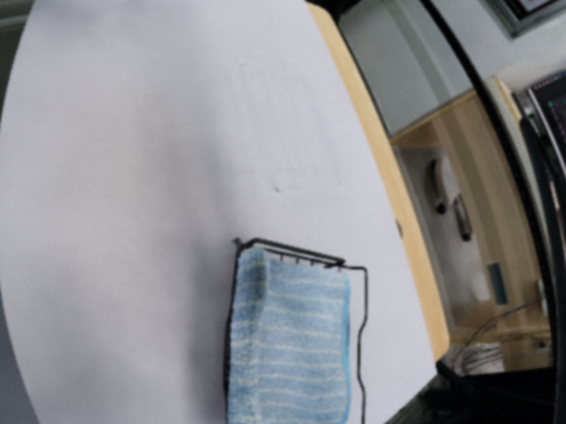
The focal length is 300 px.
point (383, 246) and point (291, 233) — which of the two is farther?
point (383, 246)

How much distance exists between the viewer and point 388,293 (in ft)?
1.275

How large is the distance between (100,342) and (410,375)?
0.393 meters

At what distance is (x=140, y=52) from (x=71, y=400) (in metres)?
0.365

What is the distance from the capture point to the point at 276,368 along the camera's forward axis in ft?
0.730

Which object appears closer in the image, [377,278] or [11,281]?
[11,281]

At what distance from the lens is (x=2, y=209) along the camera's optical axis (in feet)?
0.613

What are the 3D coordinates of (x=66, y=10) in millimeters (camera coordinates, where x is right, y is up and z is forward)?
(-286, 267, 264)

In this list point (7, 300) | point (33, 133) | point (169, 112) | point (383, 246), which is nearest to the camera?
point (7, 300)

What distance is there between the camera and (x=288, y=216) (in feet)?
1.123

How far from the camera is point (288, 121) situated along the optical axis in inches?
15.44

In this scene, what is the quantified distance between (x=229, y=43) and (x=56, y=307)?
383 mm

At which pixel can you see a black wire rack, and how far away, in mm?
(565, 319), 52 mm

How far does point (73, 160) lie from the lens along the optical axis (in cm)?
23.6

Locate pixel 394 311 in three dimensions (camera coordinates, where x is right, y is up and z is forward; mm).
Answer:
(153, -137, 384)

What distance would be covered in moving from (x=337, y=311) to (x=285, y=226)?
4.42 inches

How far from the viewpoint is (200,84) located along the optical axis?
0.338 meters

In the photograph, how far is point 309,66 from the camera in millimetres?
460
